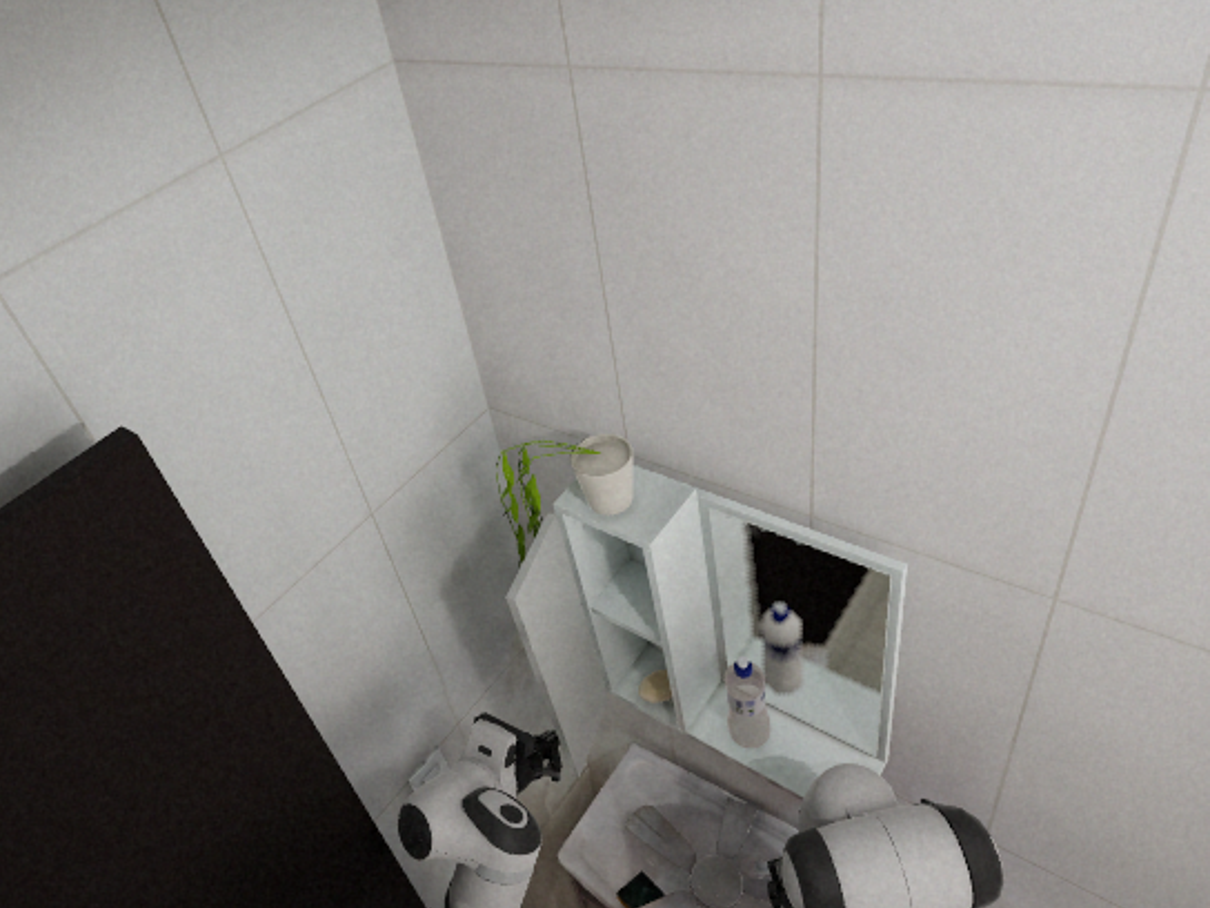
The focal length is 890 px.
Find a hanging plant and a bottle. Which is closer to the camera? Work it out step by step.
Hanging plant: at (601, 464), depth ≈ 116.7 cm
Bottle: at (748, 706), depth ≈ 132.4 cm
Depths: 116.7 < 132.4
Answer: hanging plant
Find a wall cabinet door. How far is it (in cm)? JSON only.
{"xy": [563, 648], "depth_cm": 131.8}
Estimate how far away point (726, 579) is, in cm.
129.0
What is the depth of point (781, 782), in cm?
135.5
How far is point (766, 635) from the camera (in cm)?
131.7
